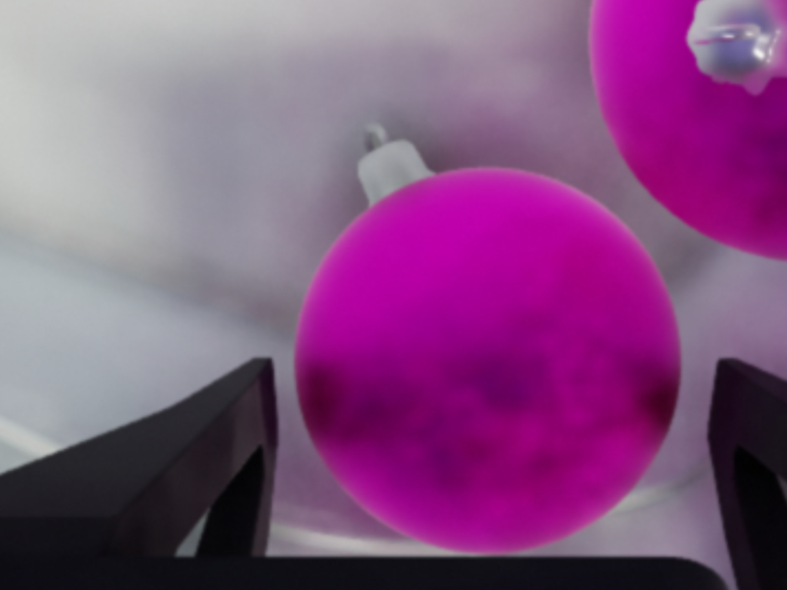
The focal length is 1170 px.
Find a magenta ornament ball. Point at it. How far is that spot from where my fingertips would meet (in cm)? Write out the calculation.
Where the fingertips would meet: at (493, 394), depth ≈ 17.6 cm
Magenta ornament ball: at (458, 343), depth ≈ 15.1 cm
Ahead = object depth - fingertip depth = 15.1 - 17.6 = -2.5 cm
Right of the fingertips ≈ -0.6 cm
Down from the fingertips ≈ -0.8 cm
Total distance = √(ahead² + right² + down²) = √((-2.5)² + (-0.6)² + (-0.8)²) = 2.7 cm
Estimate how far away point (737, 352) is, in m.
0.190
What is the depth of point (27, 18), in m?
0.168
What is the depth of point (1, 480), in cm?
10.9
